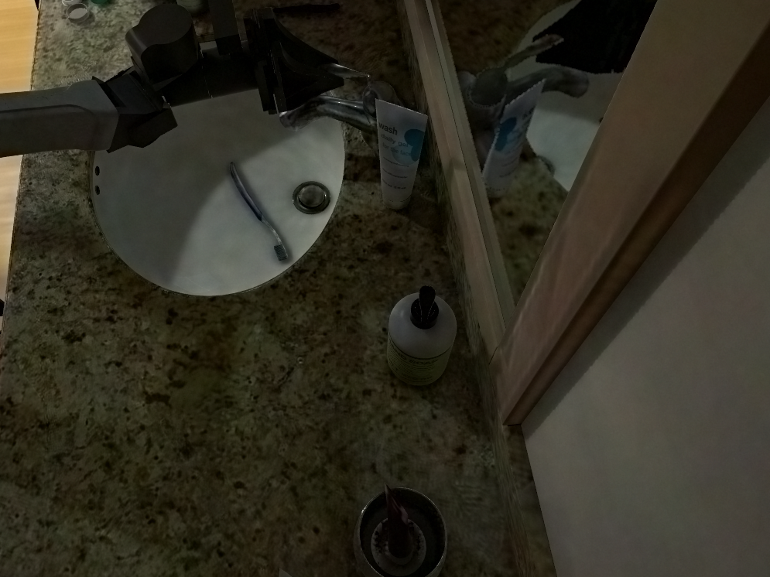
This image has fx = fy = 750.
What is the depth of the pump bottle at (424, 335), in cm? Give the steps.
True span ≈ 6.7 cm
Opposite edges: (387, 333), (454, 337)
Span in the image = sqrt((454 - 387)^2 + (337 - 333)^2) = 67 px
Distance = focal length * true span / span in the image = 750 * 6.7 / 67 = 75.0 cm
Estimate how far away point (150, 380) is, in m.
0.854
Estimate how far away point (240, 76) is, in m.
0.839
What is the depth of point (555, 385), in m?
0.599
